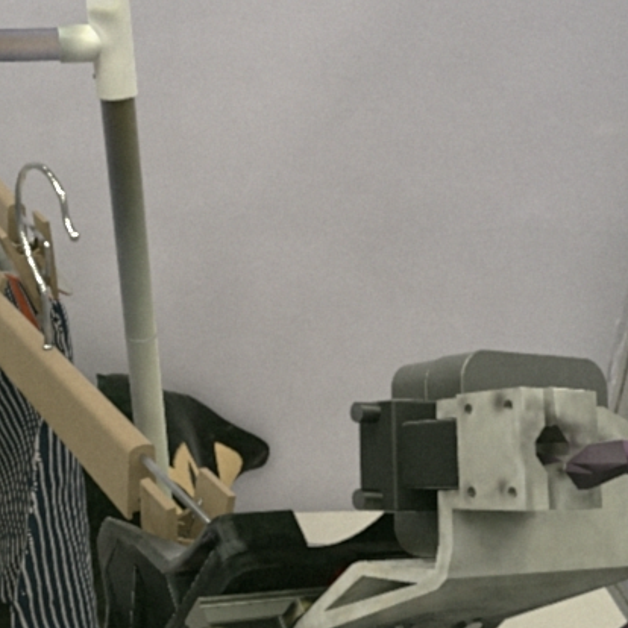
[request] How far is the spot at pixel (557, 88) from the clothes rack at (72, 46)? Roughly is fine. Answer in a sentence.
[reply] It comes to 53 cm.
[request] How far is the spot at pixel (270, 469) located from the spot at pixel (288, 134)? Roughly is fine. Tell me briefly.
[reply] 37 cm
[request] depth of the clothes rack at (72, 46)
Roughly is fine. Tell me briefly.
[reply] Looks like 56 cm.
